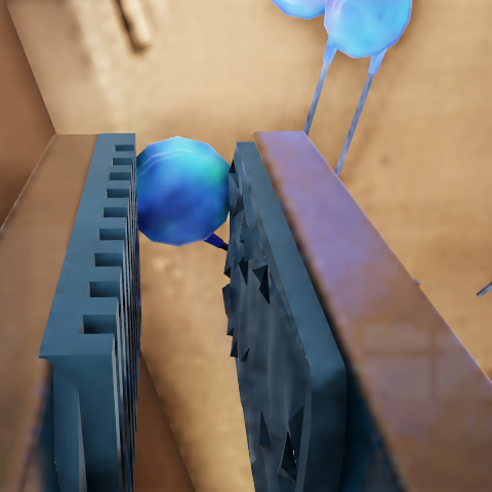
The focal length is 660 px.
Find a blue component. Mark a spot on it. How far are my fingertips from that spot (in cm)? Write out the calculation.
Where the fingertips would meet: at (179, 231), depth ≈ 7.7 cm
Blue component: at (188, 204), depth ≈ 7.3 cm
Ahead = object depth - fingertip depth = 7.3 - 7.7 = -0.4 cm
Right of the fingertips ≈ 0.1 cm
Down from the fingertips ≈ -0.3 cm
Distance = √(ahead² + right² + down²) = √((-0.4)² + 0.1² + (-0.3)²) = 0.5 cm
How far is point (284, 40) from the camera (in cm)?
10.0
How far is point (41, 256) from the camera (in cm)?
4.7
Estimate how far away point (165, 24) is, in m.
0.10
